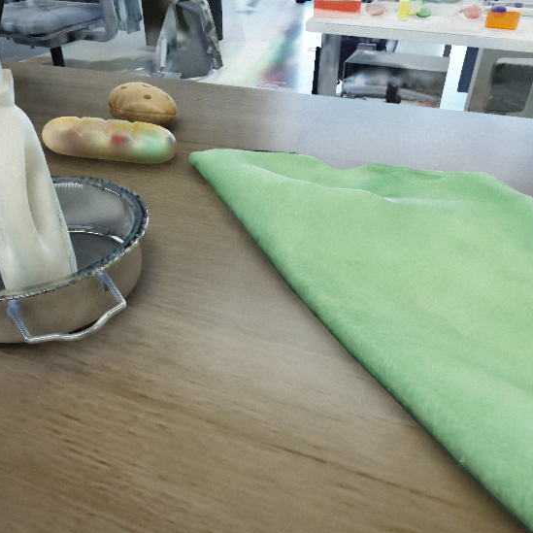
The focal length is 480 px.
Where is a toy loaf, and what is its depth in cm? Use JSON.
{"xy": [131, 149], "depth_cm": 32.8}
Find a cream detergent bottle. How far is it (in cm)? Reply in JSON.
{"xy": [17, 208], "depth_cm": 17.1}
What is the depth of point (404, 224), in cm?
23.9
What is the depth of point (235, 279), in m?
0.23
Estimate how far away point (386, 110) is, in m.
0.44
